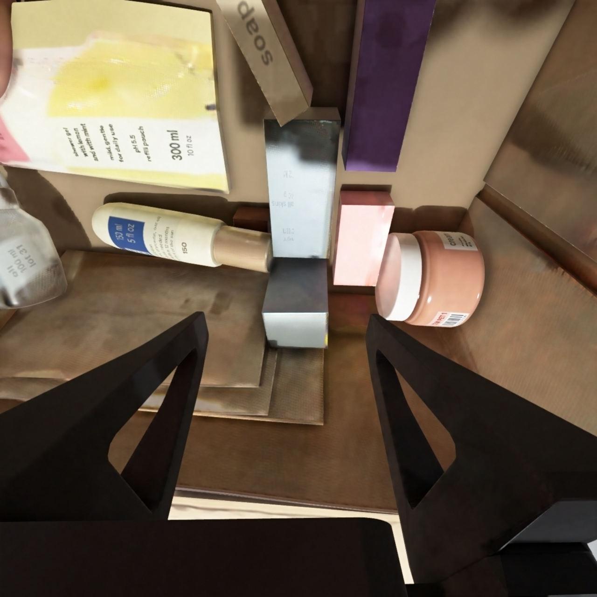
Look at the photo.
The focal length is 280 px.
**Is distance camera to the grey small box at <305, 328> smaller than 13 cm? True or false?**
false

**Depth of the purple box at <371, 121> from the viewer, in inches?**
around 7.2 in

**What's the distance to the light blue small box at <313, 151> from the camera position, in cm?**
around 19.2 cm

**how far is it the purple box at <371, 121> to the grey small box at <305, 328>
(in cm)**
around 15.6 cm

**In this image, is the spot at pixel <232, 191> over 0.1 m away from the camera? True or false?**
true

